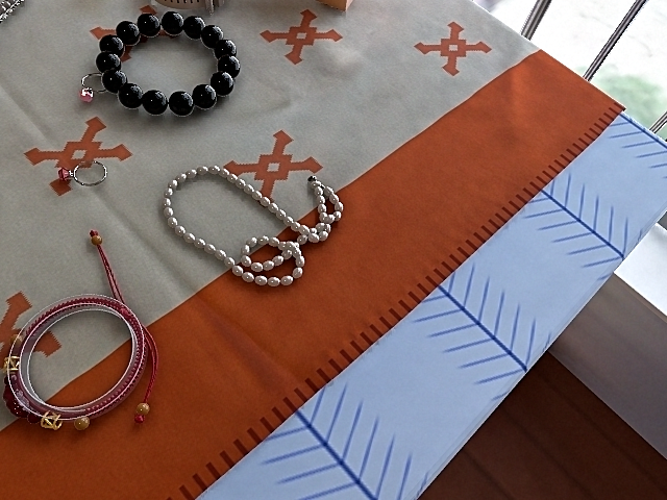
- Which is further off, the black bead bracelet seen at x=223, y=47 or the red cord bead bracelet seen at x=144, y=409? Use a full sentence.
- When the black bead bracelet seen at x=223, y=47 and the red cord bead bracelet seen at x=144, y=409 are compared by camera distance, the farther is the black bead bracelet.
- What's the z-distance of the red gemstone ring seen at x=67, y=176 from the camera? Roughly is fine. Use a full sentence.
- From the lens, the red gemstone ring seen at x=67, y=176 is about 11 in away.
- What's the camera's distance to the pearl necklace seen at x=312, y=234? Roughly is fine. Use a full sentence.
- The photo places the pearl necklace seen at x=312, y=234 at a depth of 11 in.
